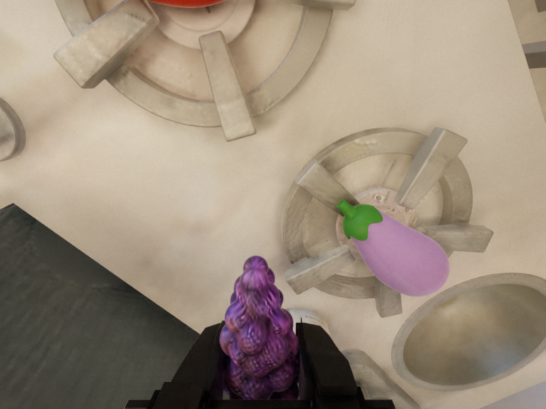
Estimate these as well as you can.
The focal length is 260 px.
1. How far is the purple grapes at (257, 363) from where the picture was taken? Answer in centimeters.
10.1
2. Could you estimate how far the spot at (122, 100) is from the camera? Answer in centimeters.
14.5
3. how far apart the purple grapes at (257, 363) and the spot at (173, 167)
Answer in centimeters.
12.0
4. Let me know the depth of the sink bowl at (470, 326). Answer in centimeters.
30.2
